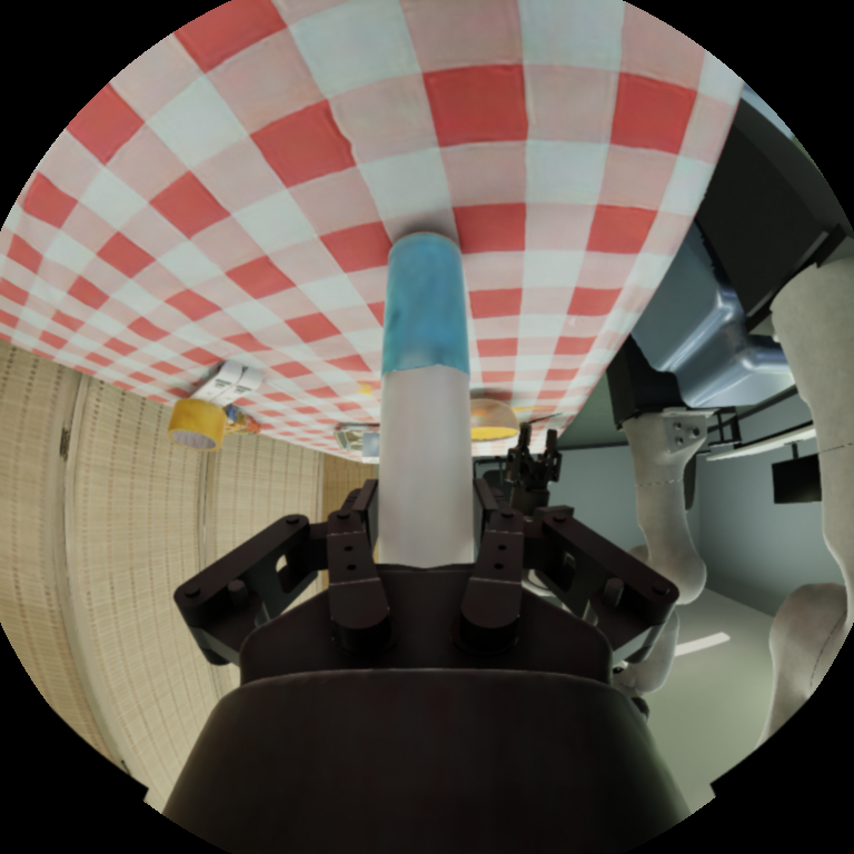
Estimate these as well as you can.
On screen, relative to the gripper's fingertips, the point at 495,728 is lower.
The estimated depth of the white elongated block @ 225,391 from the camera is 0.37 m.
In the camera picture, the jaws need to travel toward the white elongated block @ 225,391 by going up.
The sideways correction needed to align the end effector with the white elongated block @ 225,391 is 0.27 m to the left.
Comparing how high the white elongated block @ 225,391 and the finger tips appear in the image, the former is higher.
